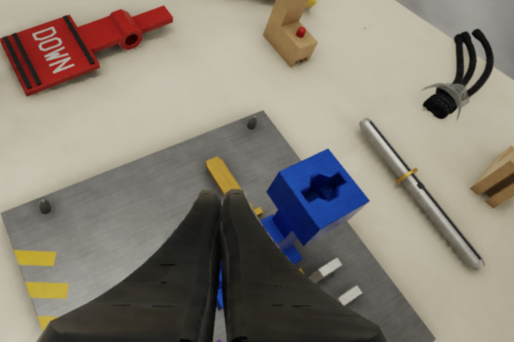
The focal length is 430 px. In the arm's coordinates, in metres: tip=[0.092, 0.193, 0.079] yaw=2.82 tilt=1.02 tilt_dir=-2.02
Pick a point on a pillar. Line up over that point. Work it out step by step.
Pillar: pixel (303, 200)
Spot straight below the gripper: (164, 330)
Gap right in the image ≈ 0.058 m
Gap up in the image ≈ 0.049 m
Image right, in the arm's axes = (cos(yaw), sin(yaw)) = (cos(2.82), sin(2.82)) = (-0.949, 0.316)
Image up, in the arm's axes = (-sin(yaw), cos(yaw)) = (-0.316, -0.949)
Move = gap right · image right + gap up · image up = 0.058 · (-0.949, 0.316) + 0.049 · (-0.316, -0.949) = (-0.071, -0.028) m
Goal = tip + move = (0.092, 0.193) + (-0.071, -0.028) = (0.021, 0.165) m
Distance to move = √((-0.071)² + (-0.028)²) = 0.076 m
Lined up before the move (within 0.02 m)? 0.076 ≥ 0.02, so no
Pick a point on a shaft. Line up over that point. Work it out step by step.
Shaft: pixel (387, 150)
Spot straight below the gripper: (164, 330)
Gap right in the image ≈ 0.176 m
Gap up in the image ≈ 0.150 m
Image right, in the arm's axes = (cos(yaw), sin(yaw)) = (cos(2.82), sin(2.82)) = (-0.949, 0.316)
Image up, in the arm's axes = (-sin(yaw), cos(yaw)) = (-0.316, -0.949)
Move = gap right · image right + gap up · image up = 0.176 · (-0.949, 0.316) + 0.150 · (-0.316, -0.949) = (-0.214, -0.087) m
Goal = tip + move = (0.092, 0.193) + (-0.214, -0.087) = (-0.122, 0.106) m
Distance to move = √((-0.214)² + (-0.087)²) = 0.231 m
Lined up before the move (within 0.02 m)? 0.231 ≥ 0.02, so no
